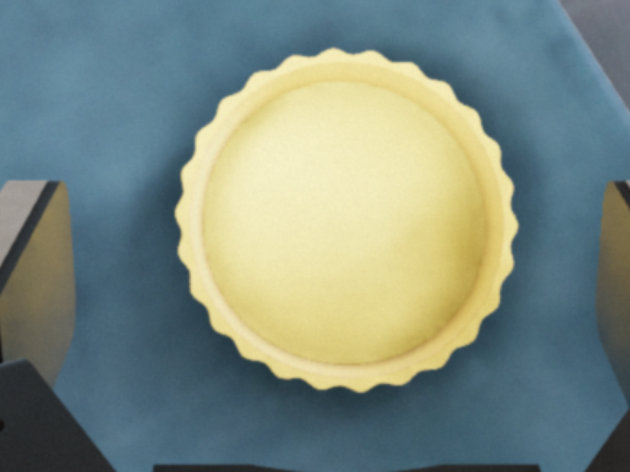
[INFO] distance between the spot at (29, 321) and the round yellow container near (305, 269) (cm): 5.6
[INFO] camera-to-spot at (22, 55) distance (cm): 19.7
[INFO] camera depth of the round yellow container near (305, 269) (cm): 19.5
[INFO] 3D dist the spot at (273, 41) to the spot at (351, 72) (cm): 1.5
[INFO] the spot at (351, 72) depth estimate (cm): 18.9
